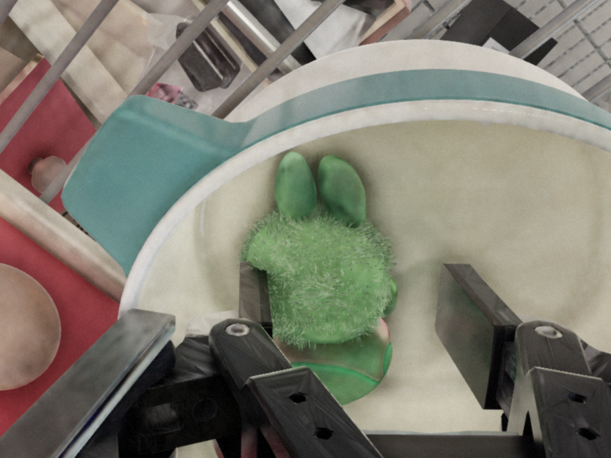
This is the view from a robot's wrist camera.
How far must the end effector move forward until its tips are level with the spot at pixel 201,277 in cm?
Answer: 1.2 cm
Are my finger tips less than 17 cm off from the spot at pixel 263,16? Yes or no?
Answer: no
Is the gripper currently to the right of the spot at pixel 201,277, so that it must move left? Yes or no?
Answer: yes
